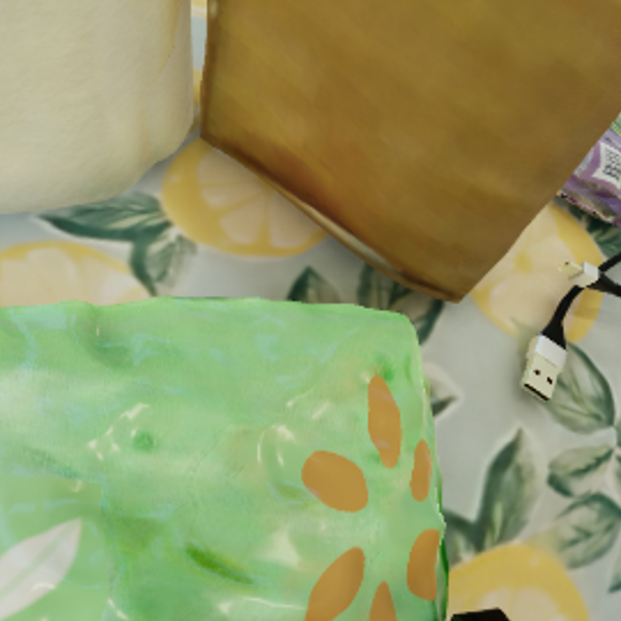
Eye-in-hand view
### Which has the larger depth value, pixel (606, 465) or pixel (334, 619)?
pixel (606, 465)

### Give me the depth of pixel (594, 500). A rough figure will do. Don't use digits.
seventeen centimetres

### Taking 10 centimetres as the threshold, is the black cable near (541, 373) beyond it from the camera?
yep

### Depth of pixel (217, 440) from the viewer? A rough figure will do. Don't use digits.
eight centimetres

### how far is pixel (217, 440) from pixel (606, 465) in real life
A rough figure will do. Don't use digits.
seventeen centimetres

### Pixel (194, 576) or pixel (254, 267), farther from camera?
pixel (254, 267)

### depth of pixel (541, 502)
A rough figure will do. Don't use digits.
seventeen centimetres

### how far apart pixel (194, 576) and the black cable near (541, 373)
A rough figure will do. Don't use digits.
fifteen centimetres

